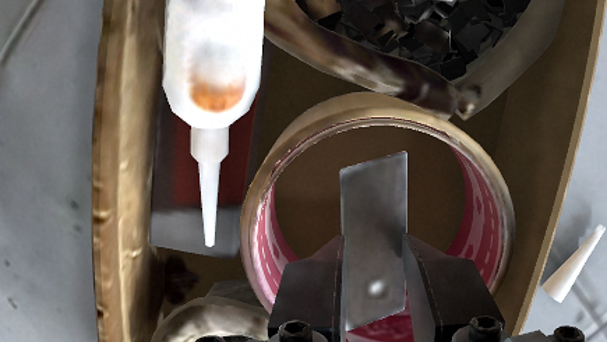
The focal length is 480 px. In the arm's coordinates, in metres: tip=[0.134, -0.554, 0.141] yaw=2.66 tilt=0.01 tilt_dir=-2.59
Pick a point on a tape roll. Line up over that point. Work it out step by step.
Tape roll: pixel (480, 214)
Going straight down, the gripper lands at: (367, 192)
Error right in the image ≈ 0.041 m
Error up in the image ≈ -0.002 m
Image right, in the arm's axes = (cos(yaw), sin(yaw)) = (cos(2.66), sin(2.66)) = (-0.886, 0.463)
Image up, in the arm's axes = (-sin(yaw), cos(yaw)) = (-0.463, -0.886)
Move = error right · image right + error up · image up = 0.041 · (-0.886, 0.463) + (-0.002) · (-0.463, -0.886) = (-0.035, 0.021) m
Goal = tip + move = (0.134, -0.554) + (-0.035, 0.021) = (0.099, -0.533) m
Length of the move = √((-0.035)² + 0.021²) = 0.041 m
Lined up before the move (within 0.02 m)? 0.041 ≥ 0.02, so no
